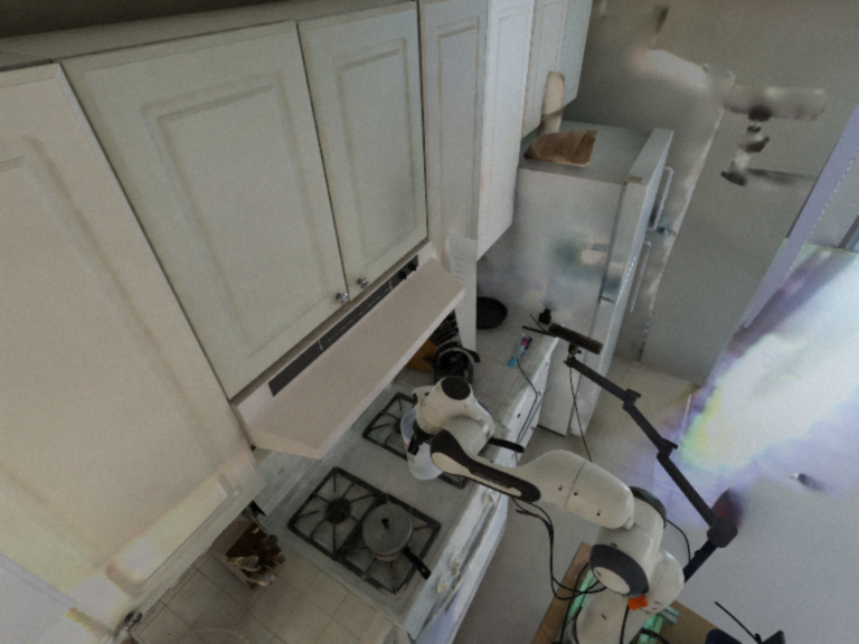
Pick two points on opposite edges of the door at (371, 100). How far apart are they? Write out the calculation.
Actual size ~ 58.4 cm
Opposite edges: (355, 11), (401, 257)
Size in pixels = sqrt((401 - 355)**2 + (257 - 11)**2) = 250 px
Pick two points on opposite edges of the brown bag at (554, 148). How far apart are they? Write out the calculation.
Actual size ~ 26.5 cm
Opposite edges: (527, 148), (592, 148)
Size in pixels = 592 - 527 = 65 px
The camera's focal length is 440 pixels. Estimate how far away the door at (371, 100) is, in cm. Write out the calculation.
Depth = focal length * actual size / size in pixels = 440 * 58.4 / 250 = 102.8 cm
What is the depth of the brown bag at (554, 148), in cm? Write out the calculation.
Depth = focal length * actual size / size in pixels = 440 * 26.5 / 65 = 179.4 cm
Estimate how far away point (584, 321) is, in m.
2.163
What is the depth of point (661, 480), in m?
2.530
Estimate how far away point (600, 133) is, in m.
2.179
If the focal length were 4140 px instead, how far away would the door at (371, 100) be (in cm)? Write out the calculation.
Depth = focal length * actual size / size in pixels = 4140 * 58.4 / 250 = 967.1 cm
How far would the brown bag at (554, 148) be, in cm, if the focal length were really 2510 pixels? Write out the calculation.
Depth = focal length * actual size / size in pixels = 2510 * 26.5 / 65 = 1023.3 cm
